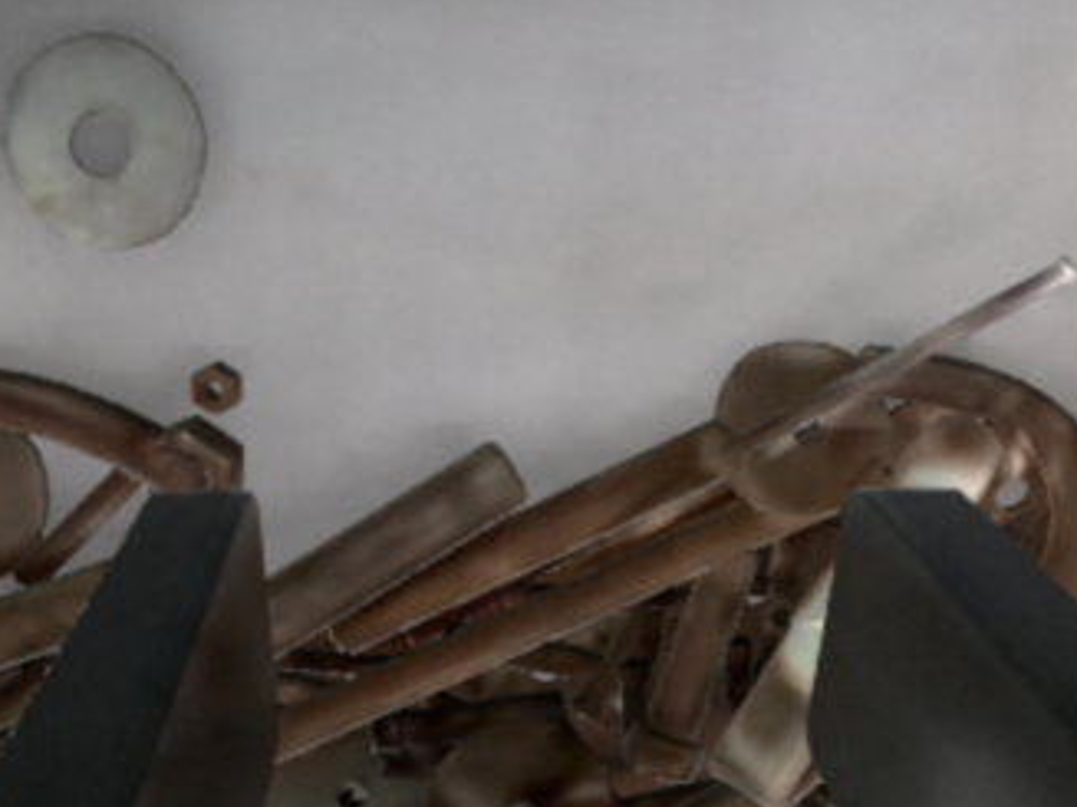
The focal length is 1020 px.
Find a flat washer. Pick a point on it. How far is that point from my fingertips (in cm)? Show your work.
Where the fingertips would meet: pixel (544, 602), depth ≈ 7.3 cm
Flat washer: pixel (156, 97), depth ≈ 13.6 cm
Ahead = object depth - fingertip depth = 13.6 - 7.3 = 6.3 cm
Right of the fingertips ≈ -4.5 cm
Down from the fingertips ≈ -6.0 cm
Distance = √(ahead² + right² + down²) = √(6.3² + (-4.5)² + (-6.0)²) = 9.8 cm
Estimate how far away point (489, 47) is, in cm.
13.8
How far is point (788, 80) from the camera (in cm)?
14.0
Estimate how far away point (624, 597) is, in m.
0.148
